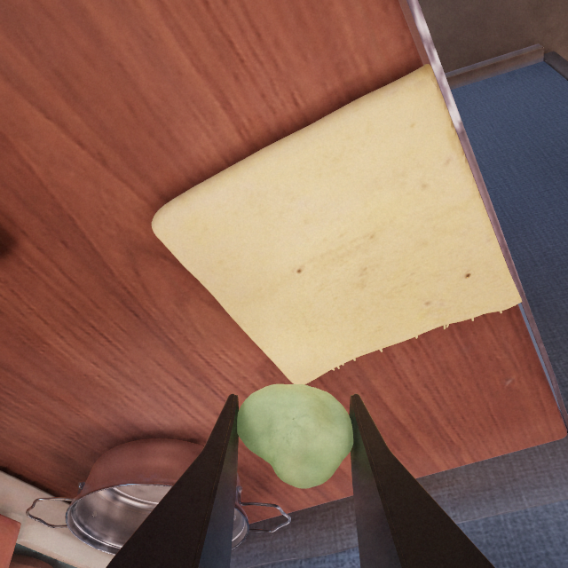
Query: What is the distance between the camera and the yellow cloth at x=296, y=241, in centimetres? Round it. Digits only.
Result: 17
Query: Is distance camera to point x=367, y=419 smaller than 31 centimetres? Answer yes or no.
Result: yes
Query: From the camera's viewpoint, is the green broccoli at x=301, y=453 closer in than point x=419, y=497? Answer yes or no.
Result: no
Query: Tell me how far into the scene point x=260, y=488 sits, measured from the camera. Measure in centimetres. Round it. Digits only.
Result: 31
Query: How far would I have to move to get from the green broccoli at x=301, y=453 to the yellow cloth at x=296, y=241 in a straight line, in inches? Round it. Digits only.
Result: 3
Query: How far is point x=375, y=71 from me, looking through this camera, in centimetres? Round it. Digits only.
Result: 15
